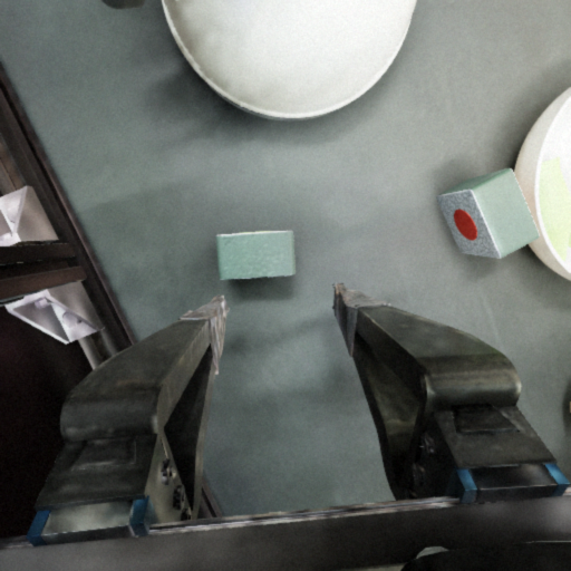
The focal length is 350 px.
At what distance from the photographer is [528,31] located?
0.628 ft

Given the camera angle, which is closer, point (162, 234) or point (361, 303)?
point (361, 303)

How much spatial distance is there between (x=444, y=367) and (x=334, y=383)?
0.15m

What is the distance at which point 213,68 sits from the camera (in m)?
0.16

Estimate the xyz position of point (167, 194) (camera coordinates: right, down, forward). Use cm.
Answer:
(-6.5, -5.1, 19.5)

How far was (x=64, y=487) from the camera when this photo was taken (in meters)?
0.06

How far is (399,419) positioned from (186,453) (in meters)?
0.06

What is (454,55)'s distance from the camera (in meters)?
0.19

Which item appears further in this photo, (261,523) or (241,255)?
(241,255)

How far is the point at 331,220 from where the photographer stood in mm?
202

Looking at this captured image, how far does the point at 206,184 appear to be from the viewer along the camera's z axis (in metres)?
0.20

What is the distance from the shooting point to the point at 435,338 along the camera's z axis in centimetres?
9.0

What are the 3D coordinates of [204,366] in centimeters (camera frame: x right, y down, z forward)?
(-2.9, 2.9, 12.4)

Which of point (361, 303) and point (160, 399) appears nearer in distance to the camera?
point (160, 399)

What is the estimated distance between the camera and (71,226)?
19.2 cm

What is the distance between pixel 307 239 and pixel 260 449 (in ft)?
0.44

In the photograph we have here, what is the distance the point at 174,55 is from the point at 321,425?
8.95 inches
